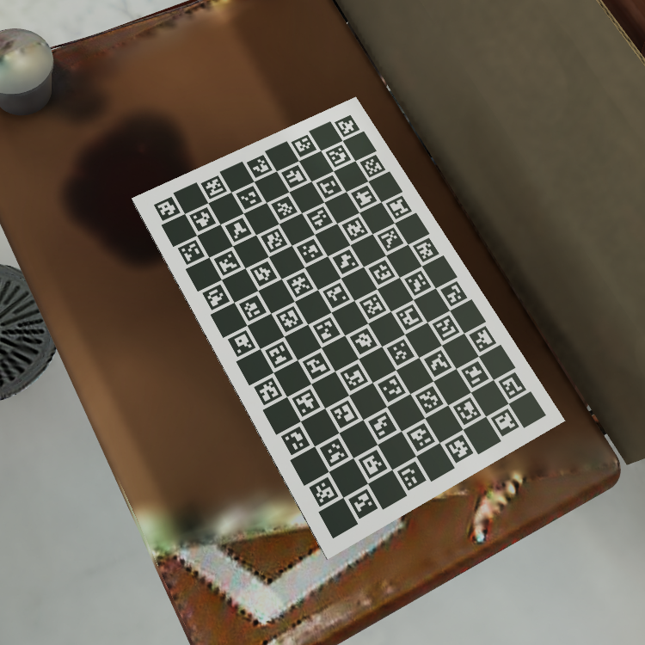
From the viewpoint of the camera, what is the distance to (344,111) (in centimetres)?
71.3

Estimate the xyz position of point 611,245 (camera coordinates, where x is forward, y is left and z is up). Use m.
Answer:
(0.691, -0.220, 0.059)

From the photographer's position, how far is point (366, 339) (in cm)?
65.8

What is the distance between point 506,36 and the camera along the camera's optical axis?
692mm

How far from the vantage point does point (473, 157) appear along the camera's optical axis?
819mm

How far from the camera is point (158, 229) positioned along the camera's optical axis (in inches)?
26.13

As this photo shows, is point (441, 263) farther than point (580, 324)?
No

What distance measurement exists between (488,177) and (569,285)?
0.402 feet

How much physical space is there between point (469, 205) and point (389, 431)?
0.309 meters

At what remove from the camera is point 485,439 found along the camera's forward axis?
647mm

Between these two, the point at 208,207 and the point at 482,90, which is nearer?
the point at 208,207

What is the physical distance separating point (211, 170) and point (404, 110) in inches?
11.48

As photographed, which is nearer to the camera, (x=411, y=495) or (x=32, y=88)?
(x=411, y=495)

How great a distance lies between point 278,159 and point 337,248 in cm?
8.7

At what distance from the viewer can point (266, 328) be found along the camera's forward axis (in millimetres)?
651

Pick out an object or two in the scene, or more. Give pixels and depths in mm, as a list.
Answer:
- calibration board [244,234]: 671 mm
- panel [506,122]: 744 mm
- cup [27,61]: 780 mm

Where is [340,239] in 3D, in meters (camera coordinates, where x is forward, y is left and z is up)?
(0.679, -0.013, 0.063)

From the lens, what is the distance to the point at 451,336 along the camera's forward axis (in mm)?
667
